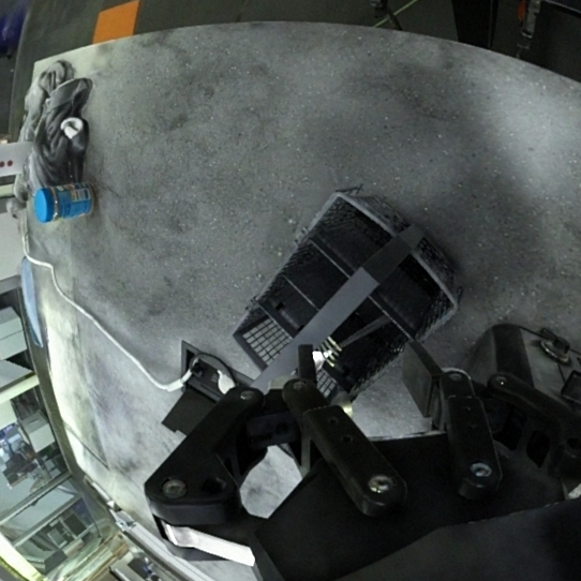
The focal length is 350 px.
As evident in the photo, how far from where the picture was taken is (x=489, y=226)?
1.135 feet

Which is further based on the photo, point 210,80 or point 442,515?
point 210,80

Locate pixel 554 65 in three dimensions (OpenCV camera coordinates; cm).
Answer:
(95.3, -82.0, 82.6)

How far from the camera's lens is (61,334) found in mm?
984

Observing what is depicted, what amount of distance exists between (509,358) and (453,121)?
0.260 meters

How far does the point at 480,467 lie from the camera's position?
6.8cm

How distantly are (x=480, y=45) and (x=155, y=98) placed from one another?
2.243ft

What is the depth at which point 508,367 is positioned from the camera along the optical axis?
27.5cm

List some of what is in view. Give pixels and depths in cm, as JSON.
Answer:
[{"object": "grey cutlery box", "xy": [346, 258], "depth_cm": 34.3}, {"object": "blue peanut butter jar", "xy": [74, 204], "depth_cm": 62.0}, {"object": "white water bottle", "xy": [11, 163], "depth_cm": 69.2}, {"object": "white cable", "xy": [93, 318], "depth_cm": 79.8}, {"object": "grey cloth", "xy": [54, 146], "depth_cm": 61.1}]

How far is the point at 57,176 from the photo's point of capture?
26.45 inches

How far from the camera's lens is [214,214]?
52.4 cm

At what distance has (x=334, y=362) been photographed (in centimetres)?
38.3

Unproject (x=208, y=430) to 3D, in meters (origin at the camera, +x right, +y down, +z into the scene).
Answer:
(-0.024, 0.041, 0.095)

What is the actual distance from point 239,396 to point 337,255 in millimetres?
249

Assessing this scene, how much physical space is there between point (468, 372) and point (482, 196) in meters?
0.216

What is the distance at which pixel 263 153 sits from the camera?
45.5 centimetres

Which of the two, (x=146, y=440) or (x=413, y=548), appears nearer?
(x=413, y=548)

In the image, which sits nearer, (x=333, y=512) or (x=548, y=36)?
(x=333, y=512)
